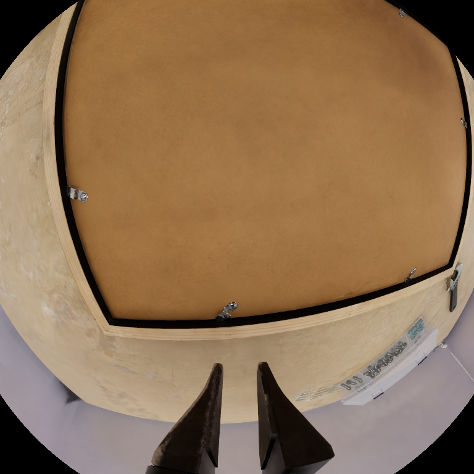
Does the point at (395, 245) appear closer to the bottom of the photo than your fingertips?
no

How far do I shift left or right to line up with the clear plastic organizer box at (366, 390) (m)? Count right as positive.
+0.209

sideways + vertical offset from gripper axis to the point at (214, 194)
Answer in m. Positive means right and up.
[-0.015, +0.120]

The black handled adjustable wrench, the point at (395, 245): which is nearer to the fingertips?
point at (395, 245)

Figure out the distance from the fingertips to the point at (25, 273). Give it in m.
0.262

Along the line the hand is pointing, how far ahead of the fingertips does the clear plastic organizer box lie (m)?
0.065

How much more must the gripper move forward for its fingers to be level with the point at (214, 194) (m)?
0.012

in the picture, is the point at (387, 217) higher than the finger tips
yes

